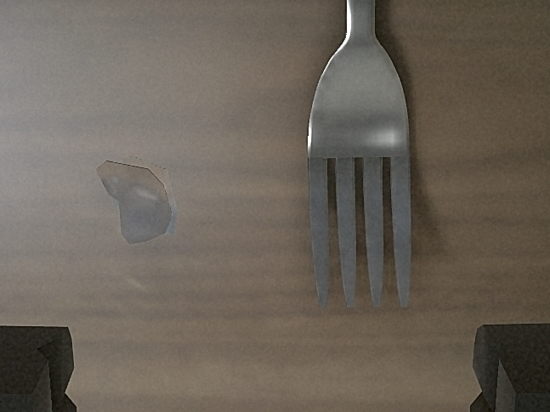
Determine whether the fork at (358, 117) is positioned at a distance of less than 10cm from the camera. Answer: No
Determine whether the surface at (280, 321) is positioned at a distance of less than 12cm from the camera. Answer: No
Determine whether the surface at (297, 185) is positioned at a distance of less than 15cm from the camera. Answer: No
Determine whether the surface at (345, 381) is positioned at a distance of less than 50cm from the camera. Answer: Yes
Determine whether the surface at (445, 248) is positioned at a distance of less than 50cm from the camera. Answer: Yes
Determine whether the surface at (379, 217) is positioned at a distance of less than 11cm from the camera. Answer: No
